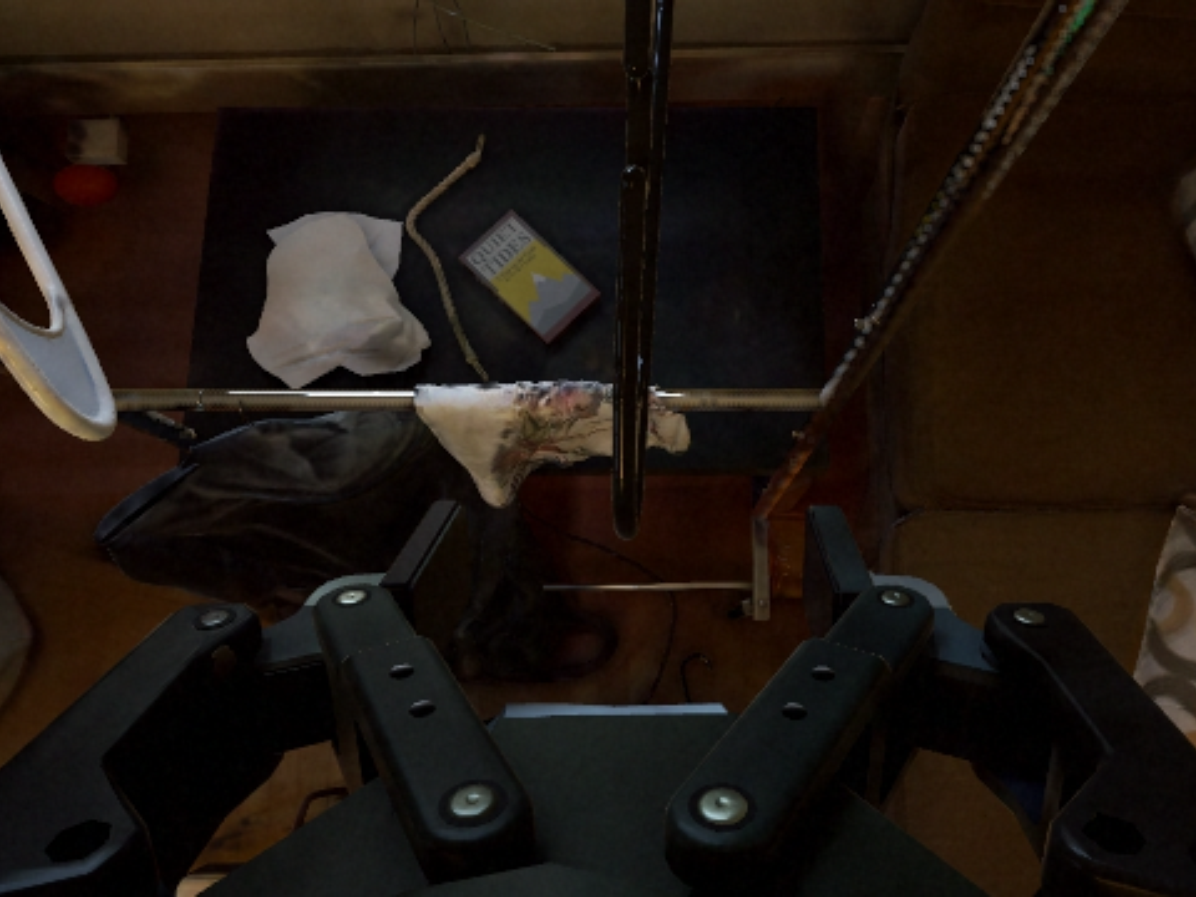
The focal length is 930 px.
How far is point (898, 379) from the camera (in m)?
1.332
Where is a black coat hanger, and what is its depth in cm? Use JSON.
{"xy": [629, 449], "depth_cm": 25.5}
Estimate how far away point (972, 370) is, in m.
1.292
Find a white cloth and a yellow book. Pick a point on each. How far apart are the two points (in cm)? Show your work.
White cloth: pixel (352, 317), depth ≈ 128.5 cm
Yellow book: pixel (559, 305), depth ≈ 130.9 cm
Difference across the image ≈ 28.4 cm
Depth difference = 130.9 - 128.5 = 2.4 cm
Straight-line distance = √(difference across the image² + depth difference²) = √(28.4² + 2.4²) = 28.5 cm
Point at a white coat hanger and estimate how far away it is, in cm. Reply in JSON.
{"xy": [36, 365], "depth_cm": 27.4}
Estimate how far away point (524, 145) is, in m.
1.381
